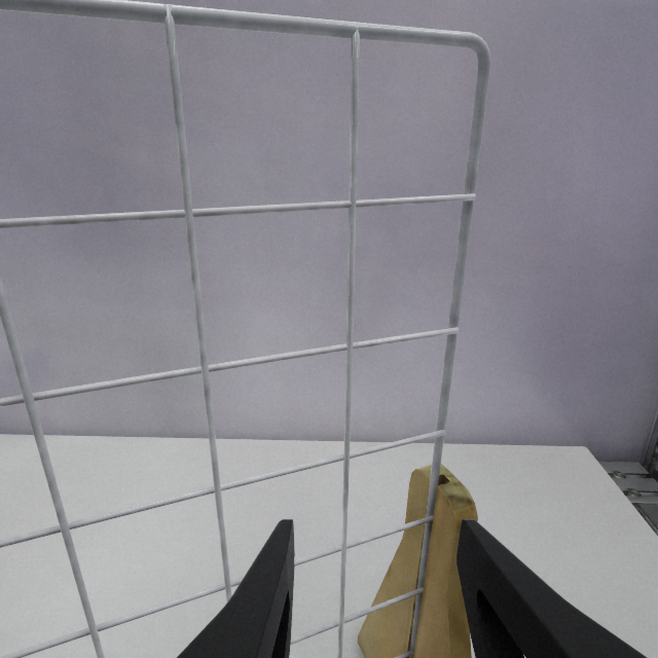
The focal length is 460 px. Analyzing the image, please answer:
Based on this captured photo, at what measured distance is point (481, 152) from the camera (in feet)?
1.441

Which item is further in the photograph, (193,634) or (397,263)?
(397,263)

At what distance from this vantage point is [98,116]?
43.9 cm

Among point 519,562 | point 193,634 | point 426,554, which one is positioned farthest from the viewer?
point 193,634

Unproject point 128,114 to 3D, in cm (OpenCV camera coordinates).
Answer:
(-19.3, -20.6, 43.7)

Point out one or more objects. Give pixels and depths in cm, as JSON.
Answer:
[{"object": "white wire grid panel", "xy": [72, 6], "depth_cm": 10.3}]

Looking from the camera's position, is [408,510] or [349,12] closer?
[408,510]

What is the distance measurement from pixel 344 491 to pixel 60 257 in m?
0.448

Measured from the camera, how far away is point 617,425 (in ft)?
1.786

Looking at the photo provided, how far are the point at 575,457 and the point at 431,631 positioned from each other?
38.7 cm

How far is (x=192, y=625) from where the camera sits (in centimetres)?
34.8

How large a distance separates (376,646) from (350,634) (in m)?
0.048

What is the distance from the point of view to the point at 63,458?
1.756ft

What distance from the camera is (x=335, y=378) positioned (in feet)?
1.754

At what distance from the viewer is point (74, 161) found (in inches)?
17.91

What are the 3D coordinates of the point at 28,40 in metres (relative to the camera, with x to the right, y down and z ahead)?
(-0.275, -0.264, 0.417)

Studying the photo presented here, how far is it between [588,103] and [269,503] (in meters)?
0.492

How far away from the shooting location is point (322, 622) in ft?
1.149
